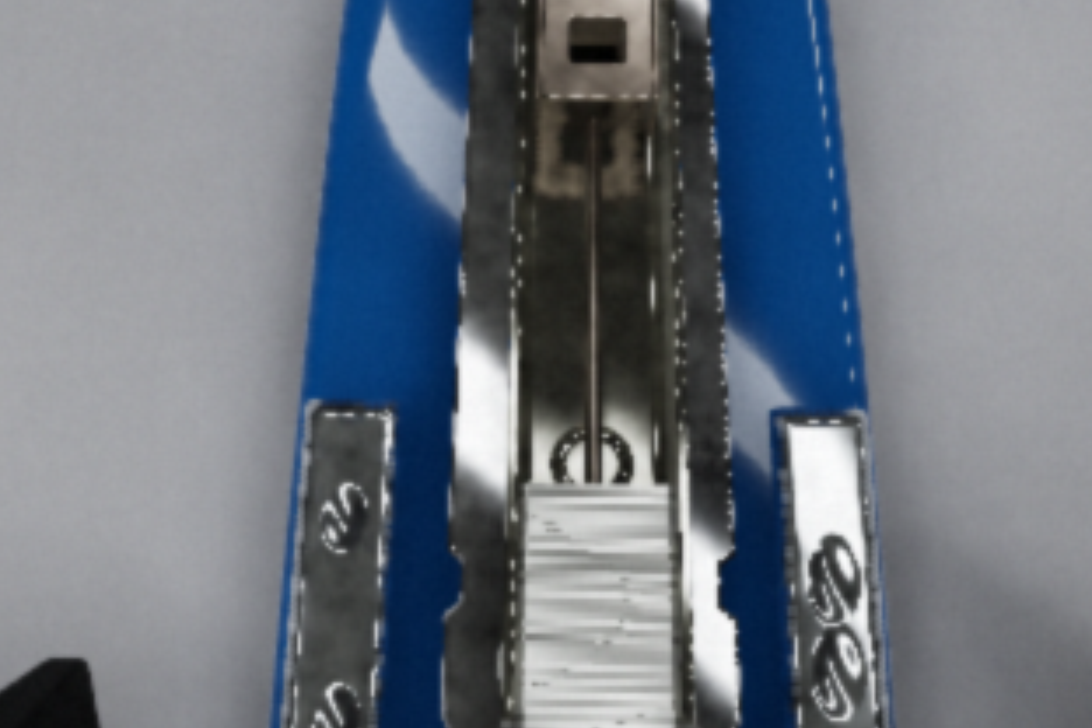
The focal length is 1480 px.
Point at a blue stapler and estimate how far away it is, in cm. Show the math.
Location: (638, 110)
Edges: (301, 364), (867, 364)
Size in the image = 867 - 301 = 566 px
Physical size ≈ 5.5 cm
Depth = focal length · physical size / size in the image = 1480 · 5.5 / 566 = 14.4 cm
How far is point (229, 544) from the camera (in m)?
0.151
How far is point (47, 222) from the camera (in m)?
0.162
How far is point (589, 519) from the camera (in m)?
0.117
